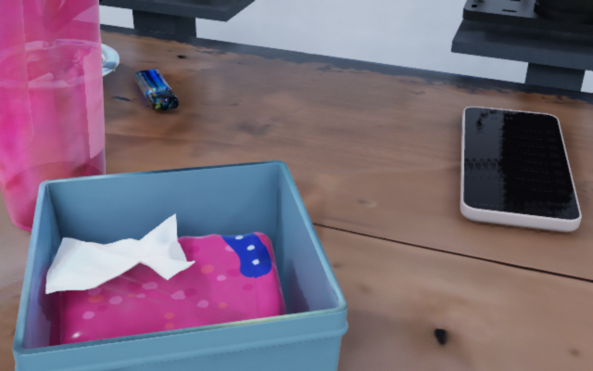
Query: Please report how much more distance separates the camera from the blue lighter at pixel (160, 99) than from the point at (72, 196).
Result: Looks like 256 mm.
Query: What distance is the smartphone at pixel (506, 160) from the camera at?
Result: 528 mm from the camera.
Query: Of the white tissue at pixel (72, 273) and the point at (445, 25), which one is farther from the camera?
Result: The farther one is the point at (445, 25).
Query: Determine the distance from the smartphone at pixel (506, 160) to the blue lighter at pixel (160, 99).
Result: Estimated: 278 mm.
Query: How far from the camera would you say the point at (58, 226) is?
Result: About 359 mm from the camera.
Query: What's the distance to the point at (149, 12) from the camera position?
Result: Depth: 881 mm.
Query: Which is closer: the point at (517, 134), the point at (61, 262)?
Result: It looks like the point at (61, 262) is nearer.
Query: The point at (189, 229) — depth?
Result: Around 376 mm.
